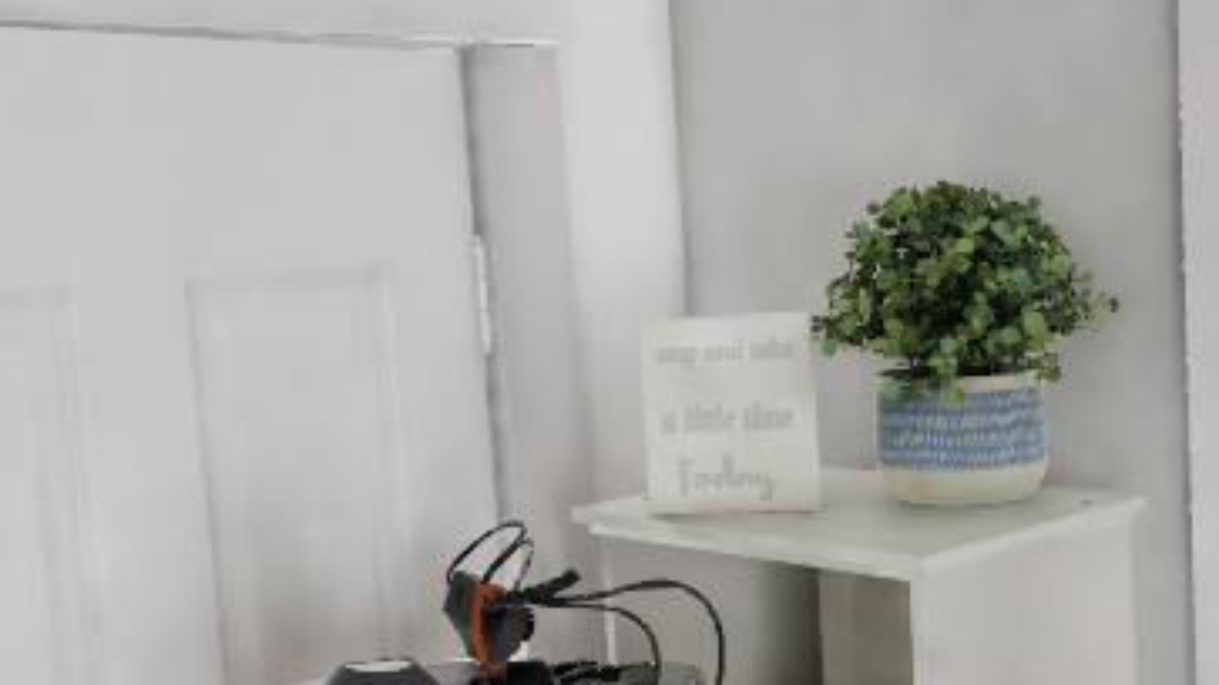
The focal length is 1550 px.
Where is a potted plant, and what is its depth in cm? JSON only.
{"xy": [965, 411], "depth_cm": 128.7}
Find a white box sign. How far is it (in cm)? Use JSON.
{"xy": [757, 377], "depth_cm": 133.4}
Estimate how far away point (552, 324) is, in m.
1.592
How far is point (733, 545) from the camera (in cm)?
129.2
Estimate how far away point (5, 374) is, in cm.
121.2
